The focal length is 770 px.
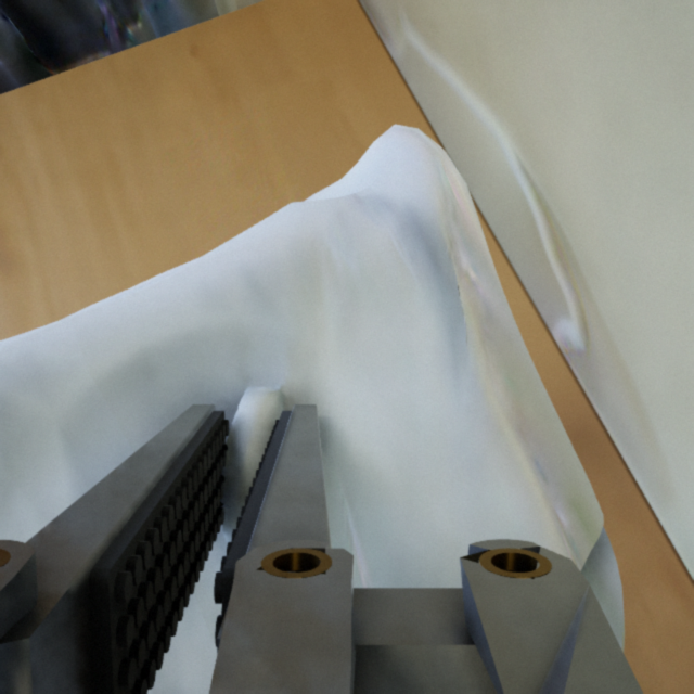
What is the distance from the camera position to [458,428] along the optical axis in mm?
163

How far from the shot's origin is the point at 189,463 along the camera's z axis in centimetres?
11.4

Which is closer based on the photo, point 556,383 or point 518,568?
point 518,568

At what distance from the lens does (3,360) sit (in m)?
0.159

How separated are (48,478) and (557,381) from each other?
0.401 m

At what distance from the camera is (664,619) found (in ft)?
1.465

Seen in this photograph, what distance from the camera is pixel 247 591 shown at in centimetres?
5.9

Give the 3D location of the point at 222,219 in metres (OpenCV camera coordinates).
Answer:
(-0.092, -0.095, 0.570)

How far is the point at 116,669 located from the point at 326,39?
62.2 centimetres

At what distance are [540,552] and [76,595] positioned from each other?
4.3cm

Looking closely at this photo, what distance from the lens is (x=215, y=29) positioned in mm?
643

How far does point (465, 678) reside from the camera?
61 mm

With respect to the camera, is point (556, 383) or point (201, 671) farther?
point (556, 383)

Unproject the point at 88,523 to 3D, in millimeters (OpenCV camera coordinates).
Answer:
(-29, 20, 86)

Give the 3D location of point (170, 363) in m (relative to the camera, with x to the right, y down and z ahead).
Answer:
(-0.036, 0.003, 0.157)

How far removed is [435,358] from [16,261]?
1.588 feet

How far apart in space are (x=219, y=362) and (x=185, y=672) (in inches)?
2.46

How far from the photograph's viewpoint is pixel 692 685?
433 mm

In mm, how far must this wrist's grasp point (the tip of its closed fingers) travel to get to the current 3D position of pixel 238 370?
21

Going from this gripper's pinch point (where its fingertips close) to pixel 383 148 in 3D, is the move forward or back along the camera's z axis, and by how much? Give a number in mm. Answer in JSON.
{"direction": "forward", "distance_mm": 34}

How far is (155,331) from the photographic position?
0.156m

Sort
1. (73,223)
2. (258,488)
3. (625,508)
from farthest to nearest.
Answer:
(73,223), (625,508), (258,488)

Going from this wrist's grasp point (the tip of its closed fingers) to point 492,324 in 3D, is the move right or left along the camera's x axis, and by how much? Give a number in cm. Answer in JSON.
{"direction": "right", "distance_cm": 5.0}

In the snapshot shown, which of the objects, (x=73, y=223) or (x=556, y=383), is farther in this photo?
(x=73, y=223)

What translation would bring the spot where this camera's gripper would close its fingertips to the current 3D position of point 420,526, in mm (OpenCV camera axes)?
(33, 15, 12)

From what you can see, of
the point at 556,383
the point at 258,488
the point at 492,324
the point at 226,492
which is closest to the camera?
the point at 258,488

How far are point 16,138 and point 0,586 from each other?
2.058 feet
